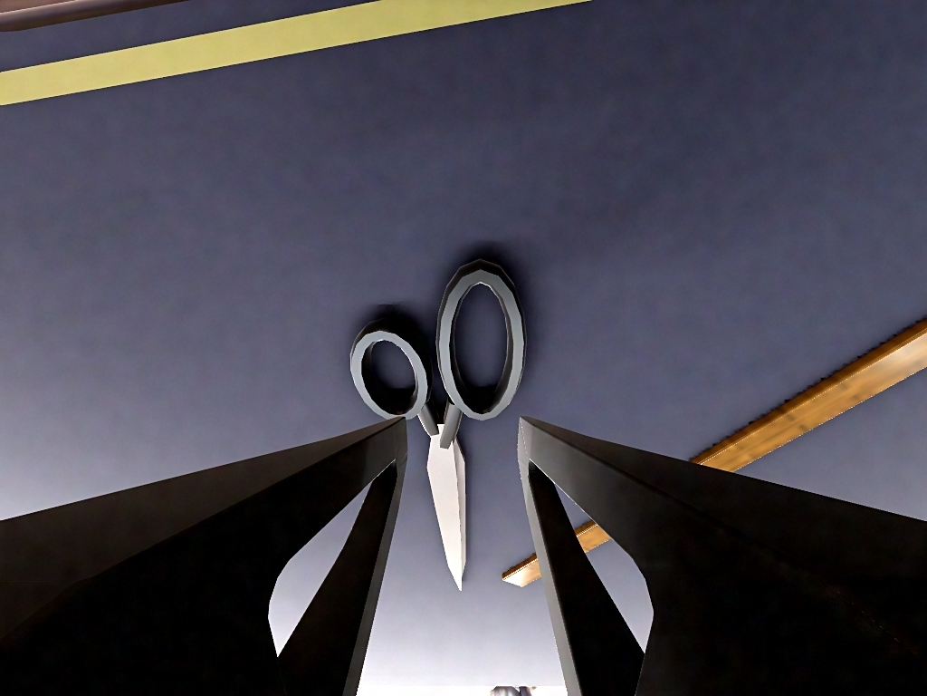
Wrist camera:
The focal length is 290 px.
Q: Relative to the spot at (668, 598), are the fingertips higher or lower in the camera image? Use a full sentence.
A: In the camera image, the fingertips appear higher than the spot at (668, 598).
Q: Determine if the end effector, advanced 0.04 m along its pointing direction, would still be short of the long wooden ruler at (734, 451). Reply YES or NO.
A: YES.
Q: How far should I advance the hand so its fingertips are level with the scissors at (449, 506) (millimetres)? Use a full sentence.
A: Moving straight along its axis, the tool tip reaches the level of the scissors at (449, 506) after 74 mm.
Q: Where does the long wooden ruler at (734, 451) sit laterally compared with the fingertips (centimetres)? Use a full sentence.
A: Relative to the jaws, the side-to-side position of the long wooden ruler at (734, 451) is 15.2 cm right.
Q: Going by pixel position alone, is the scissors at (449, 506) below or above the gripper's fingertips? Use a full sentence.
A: The scissors at (449, 506) appears below the gripper's fingertips in the 2D image.
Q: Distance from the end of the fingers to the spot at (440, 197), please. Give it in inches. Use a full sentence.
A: The spot at (440, 197) is located 3.3 in from the end effector's fingertips.
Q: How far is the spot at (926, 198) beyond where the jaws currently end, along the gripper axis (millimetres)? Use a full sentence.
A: The fingertips would come level with the spot at (926, 198) after a forward move of 30 mm.
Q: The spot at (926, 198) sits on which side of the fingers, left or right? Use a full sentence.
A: The spot at (926, 198) is positioned to the gripper's right.
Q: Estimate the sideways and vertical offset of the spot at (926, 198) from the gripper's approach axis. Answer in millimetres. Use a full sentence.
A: The in-plane displacement from the gripper axis to the spot at (926, 198) amounts to 164 mm right and 75 mm up.
